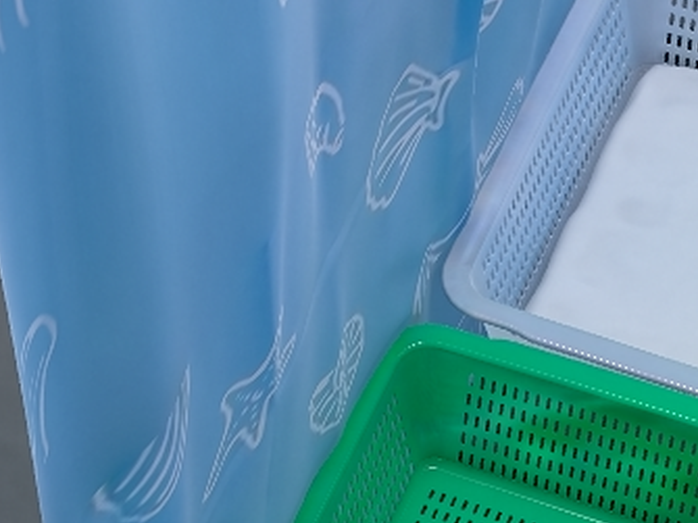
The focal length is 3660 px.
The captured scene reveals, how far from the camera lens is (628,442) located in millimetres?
2229

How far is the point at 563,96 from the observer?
93.39 inches

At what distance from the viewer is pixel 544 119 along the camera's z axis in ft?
7.71

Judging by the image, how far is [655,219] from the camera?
7.860ft

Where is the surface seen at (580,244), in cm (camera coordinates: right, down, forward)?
(15.0, -1.1, 237.9)

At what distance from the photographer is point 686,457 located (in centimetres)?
221.7

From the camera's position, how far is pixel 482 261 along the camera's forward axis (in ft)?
7.51

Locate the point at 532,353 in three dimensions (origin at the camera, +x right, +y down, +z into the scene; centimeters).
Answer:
(11.2, 5.6, 223.4)

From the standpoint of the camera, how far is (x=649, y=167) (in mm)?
2420

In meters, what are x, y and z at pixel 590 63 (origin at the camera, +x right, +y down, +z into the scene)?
(0.159, -0.130, 2.407)

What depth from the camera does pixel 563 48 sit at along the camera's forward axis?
2.38m

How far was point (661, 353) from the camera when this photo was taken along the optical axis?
2.33m

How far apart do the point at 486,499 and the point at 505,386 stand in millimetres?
92
